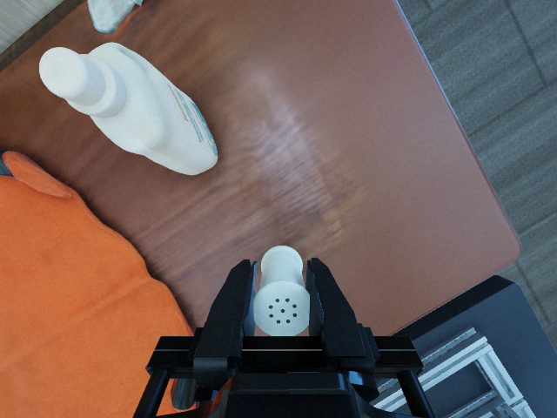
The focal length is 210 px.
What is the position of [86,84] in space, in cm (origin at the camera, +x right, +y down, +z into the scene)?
(-5.8, -3.8, 6.3)

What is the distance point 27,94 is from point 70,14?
0.065m

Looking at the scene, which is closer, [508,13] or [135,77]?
[135,77]

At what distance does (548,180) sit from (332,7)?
136.8 centimetres

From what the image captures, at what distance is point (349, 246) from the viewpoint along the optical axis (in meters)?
0.169

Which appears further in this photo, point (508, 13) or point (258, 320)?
point (508, 13)

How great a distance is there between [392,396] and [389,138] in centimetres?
27.6

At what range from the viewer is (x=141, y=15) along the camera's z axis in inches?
5.72

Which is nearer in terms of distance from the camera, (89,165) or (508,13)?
(89,165)

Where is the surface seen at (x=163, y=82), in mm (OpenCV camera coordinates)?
(-56, -62, 103)

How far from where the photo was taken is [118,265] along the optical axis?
16.7cm

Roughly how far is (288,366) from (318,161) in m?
0.128

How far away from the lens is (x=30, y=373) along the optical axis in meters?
0.182

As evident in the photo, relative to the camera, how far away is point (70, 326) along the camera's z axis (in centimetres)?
17.3

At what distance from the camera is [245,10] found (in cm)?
14.5

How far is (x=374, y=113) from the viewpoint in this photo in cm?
15.4

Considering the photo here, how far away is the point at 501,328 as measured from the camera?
9.57 inches
